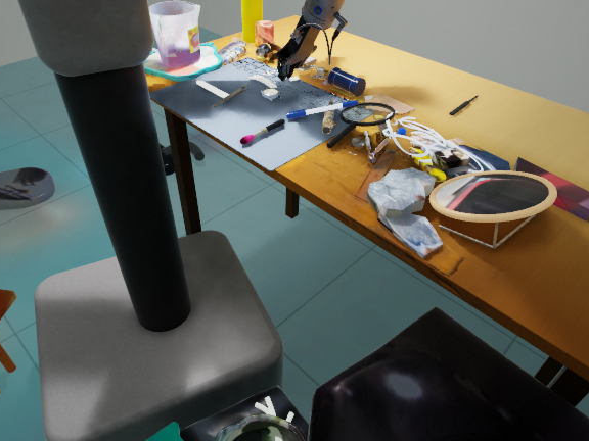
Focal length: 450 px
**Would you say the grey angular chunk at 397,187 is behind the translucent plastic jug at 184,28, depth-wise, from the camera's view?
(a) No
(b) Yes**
a

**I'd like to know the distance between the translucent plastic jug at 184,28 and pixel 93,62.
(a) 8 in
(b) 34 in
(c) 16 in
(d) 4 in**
c

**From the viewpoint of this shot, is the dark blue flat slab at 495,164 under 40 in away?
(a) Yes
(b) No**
a

